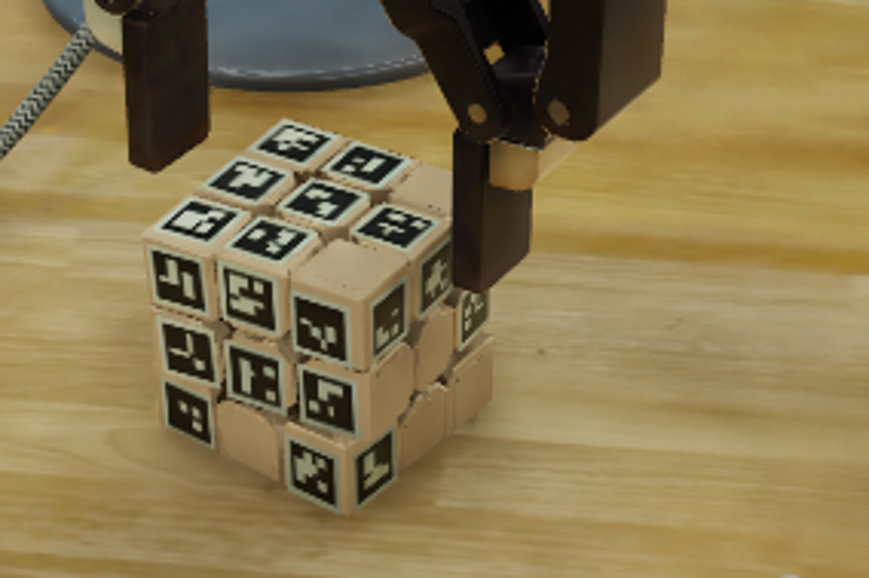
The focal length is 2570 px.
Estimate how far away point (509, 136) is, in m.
0.507
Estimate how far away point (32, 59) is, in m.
0.715
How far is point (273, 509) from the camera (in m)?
0.563
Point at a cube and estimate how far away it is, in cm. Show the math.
Pixel: (325, 392)
Endpoints: (208, 179), (431, 445)
Apparent span = √((431 - 208)² + (445 - 179)²) = 347 px
Actual span ≈ 7.6 cm
Distance from the camera = focal length · actual span / apparent span = 2570 · 7.6 / 347 = 56.3 cm
